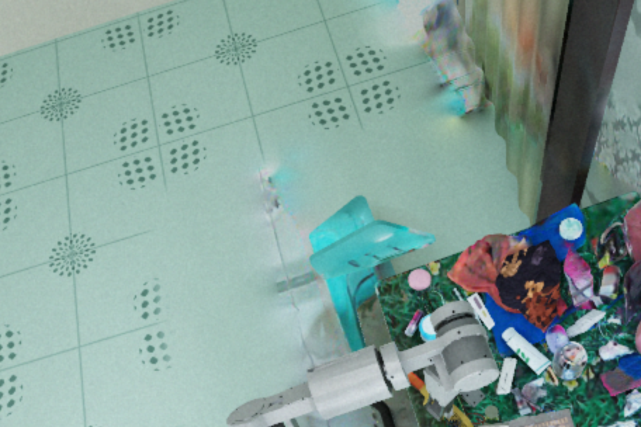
Before I pick it up, is the dark patterned cloth at (536, 274) wider than 0.07 m?
[a] Yes
[b] No
=> a
Tell me how far it is between the dark patterned cloth at (536, 274) and the teal plastic chair at (350, 253).
[a] 0.20 m
[b] 0.40 m
=> b
